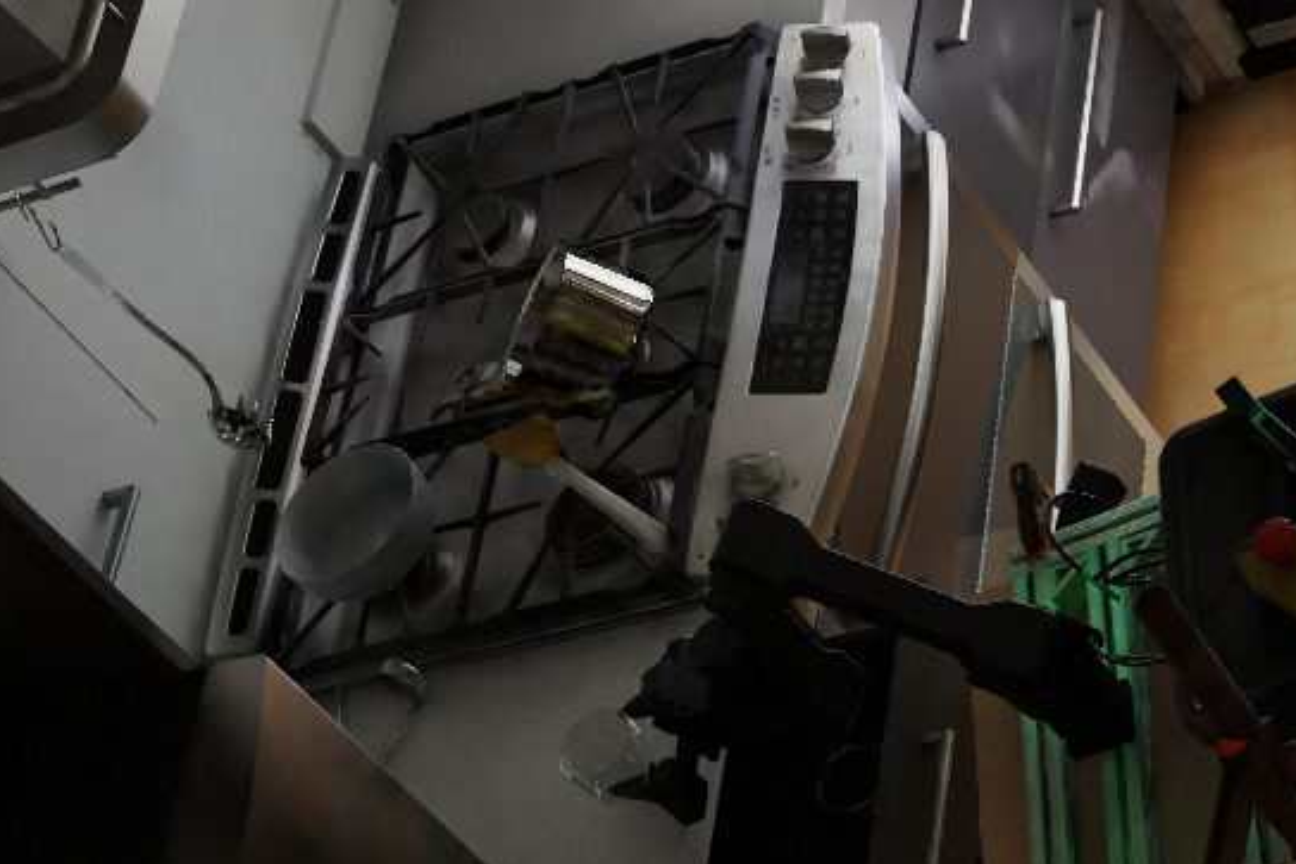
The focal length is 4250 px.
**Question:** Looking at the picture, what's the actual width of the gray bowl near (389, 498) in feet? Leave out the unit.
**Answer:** 0.6

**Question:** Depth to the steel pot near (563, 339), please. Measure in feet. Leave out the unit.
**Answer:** 14.2

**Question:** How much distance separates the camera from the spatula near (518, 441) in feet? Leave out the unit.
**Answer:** 14.5

